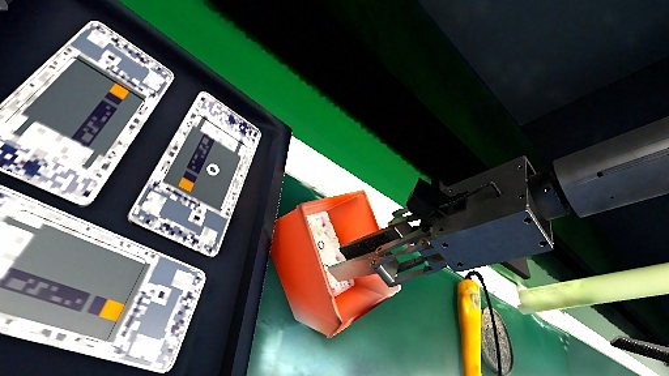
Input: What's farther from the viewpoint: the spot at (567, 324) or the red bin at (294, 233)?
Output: The spot at (567, 324), it's more distant.
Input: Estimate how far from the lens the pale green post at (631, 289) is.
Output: That's 27.5 inches.
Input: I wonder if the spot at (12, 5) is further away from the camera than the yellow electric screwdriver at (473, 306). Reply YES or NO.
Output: NO
